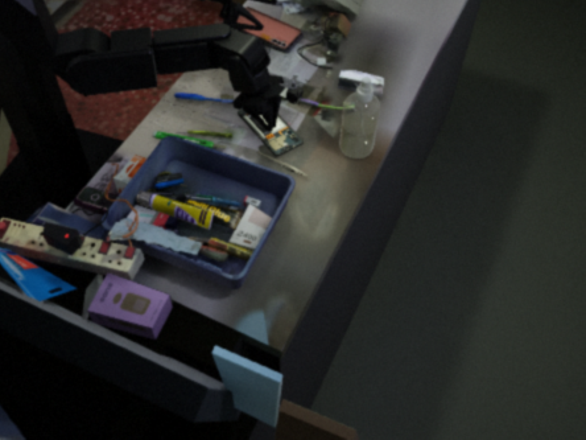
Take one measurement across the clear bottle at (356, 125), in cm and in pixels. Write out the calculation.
Real size ~ 7.0 cm
Endpoints: (342, 123), (377, 128)
Apparent size = sqrt((377 - 342)**2 + (128 - 123)**2) = 35 px
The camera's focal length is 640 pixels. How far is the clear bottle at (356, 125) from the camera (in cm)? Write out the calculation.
Distance from the camera = focal length * real size / apparent size = 640 * 7.0 / 35 = 128.0 cm
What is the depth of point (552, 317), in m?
1.976
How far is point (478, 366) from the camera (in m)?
1.885
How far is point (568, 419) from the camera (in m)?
1.780
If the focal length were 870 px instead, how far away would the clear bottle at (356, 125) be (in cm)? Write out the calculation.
Distance from the camera = focal length * real size / apparent size = 870 * 7.0 / 35 = 174.0 cm
